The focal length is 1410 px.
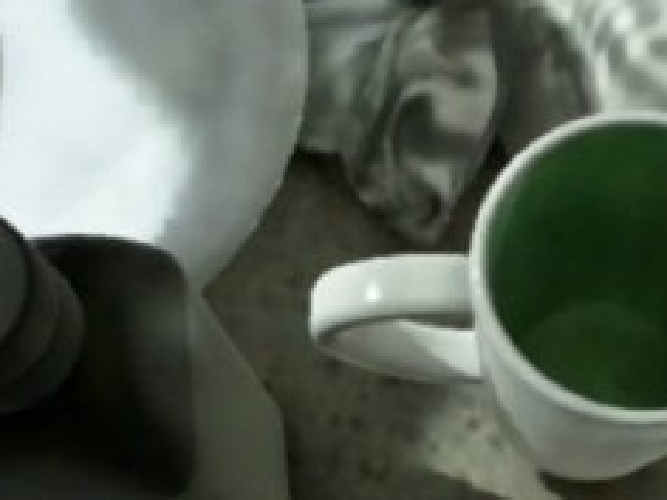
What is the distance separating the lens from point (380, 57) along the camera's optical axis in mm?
500

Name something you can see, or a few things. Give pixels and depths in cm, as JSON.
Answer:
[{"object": "white mug", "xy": [657, 309], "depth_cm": 46.0}]

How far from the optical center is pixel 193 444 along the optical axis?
0.306 m

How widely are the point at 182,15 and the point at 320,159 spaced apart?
0.241ft

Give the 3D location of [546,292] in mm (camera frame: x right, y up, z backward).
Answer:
(70, -14, -461)

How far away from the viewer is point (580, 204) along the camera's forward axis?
0.400 m

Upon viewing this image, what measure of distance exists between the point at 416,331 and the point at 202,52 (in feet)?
0.496

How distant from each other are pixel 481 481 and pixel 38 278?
0.259 meters

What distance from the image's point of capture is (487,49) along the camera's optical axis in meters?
0.484

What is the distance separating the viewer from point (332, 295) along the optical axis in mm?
367

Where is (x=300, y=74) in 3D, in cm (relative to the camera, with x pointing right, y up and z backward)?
(-1.1, 6.0, -49.0)

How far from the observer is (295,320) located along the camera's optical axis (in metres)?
0.495

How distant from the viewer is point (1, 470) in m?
0.280

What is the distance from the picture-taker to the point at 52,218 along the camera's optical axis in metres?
0.505
